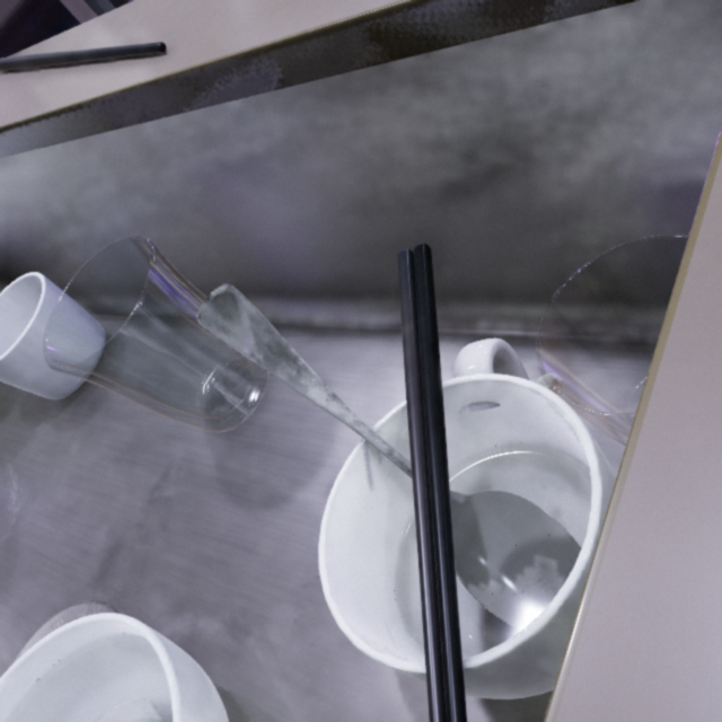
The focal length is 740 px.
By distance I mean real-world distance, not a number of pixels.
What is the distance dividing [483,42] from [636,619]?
212 mm

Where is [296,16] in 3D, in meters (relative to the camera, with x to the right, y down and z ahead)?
(-0.025, -0.134, 0.286)

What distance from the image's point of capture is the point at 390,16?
0.25 meters

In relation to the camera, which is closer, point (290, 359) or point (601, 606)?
point (601, 606)

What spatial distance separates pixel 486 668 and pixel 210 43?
10.71 inches

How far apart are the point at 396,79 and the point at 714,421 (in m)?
0.22

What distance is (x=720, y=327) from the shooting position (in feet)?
0.39

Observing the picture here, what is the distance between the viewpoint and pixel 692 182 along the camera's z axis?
265mm

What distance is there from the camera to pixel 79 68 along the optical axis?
1.370 feet

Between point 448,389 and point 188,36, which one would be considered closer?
point 448,389

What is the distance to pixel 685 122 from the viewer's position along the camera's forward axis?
0.808ft

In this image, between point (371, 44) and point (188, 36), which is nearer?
point (371, 44)

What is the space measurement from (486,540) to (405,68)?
0.18m

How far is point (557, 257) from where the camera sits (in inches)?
13.09

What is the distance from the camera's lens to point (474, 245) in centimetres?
35.2

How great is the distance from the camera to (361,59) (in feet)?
0.89

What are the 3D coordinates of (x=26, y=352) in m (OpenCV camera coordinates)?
(-0.249, -0.006, 0.549)
